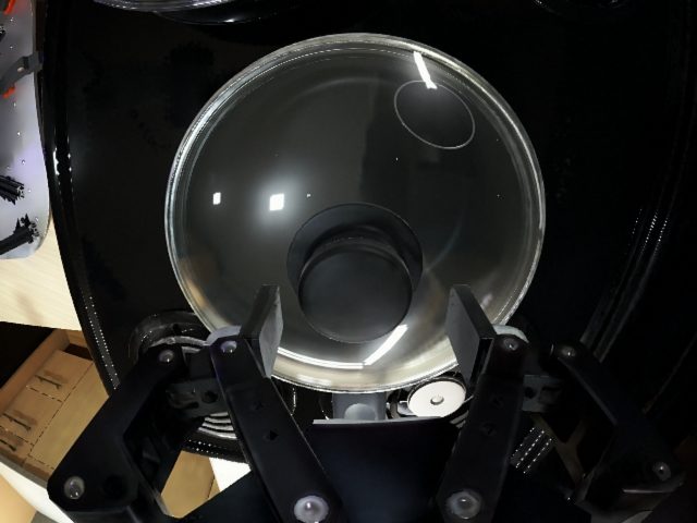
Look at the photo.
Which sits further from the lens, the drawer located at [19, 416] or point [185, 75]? the drawer located at [19, 416]
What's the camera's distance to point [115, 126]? roughly 21.9 centimetres
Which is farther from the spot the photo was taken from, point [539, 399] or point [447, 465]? point [539, 399]
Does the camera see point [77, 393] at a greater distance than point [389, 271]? yes
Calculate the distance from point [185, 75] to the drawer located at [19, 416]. roughly 178.8 centimetres
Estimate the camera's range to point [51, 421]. roughly 103.6 centimetres
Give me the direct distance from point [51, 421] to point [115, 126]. roughly 160.4 centimetres
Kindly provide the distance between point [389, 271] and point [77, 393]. roughly 179.2 centimetres
